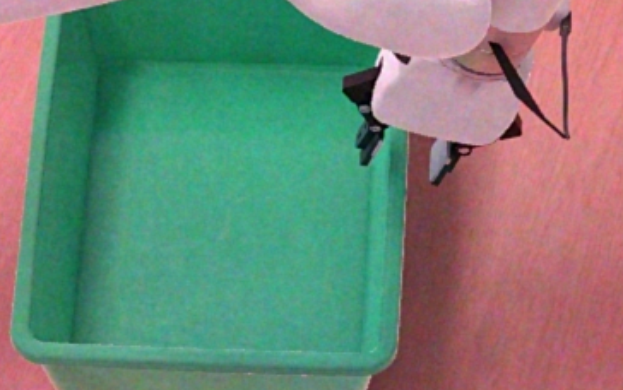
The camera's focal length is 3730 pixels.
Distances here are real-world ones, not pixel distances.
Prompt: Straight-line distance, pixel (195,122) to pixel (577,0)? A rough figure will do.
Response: roughly 1 foot

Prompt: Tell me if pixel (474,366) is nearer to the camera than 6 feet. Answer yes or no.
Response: no

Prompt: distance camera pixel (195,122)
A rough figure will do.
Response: Maybe 10 feet.

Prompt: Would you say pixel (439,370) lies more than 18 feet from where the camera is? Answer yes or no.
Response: no

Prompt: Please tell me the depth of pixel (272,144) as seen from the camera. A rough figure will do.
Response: 10 feet, roughly.

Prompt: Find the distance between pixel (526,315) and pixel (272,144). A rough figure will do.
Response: 1 foot or so.

